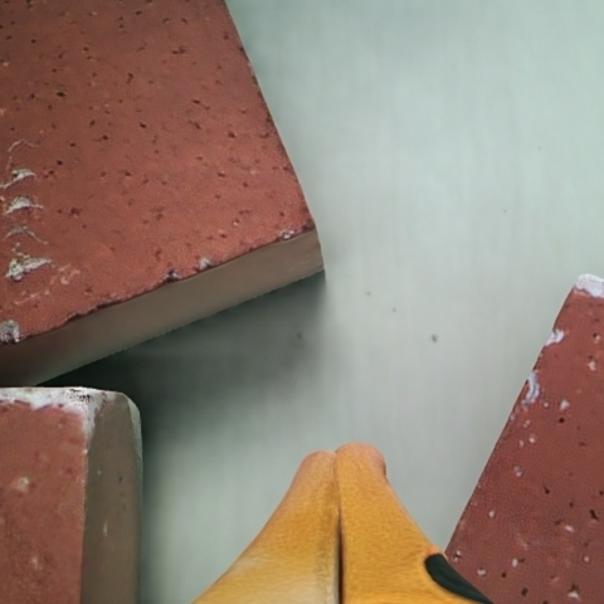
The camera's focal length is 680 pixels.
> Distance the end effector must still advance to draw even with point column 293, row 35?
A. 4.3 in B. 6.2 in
B
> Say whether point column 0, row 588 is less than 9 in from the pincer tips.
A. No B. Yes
B
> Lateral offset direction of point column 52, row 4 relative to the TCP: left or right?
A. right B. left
B
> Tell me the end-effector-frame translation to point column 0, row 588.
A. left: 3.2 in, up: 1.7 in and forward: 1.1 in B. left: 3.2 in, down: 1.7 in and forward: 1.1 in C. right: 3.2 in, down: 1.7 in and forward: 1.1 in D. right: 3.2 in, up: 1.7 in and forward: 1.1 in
B
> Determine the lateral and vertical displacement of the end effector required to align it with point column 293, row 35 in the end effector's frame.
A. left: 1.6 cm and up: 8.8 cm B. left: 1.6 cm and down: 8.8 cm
A
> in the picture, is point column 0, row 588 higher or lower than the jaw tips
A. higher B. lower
B
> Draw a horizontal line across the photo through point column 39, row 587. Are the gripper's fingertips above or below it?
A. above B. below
A
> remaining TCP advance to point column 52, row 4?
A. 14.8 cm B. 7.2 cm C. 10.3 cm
C
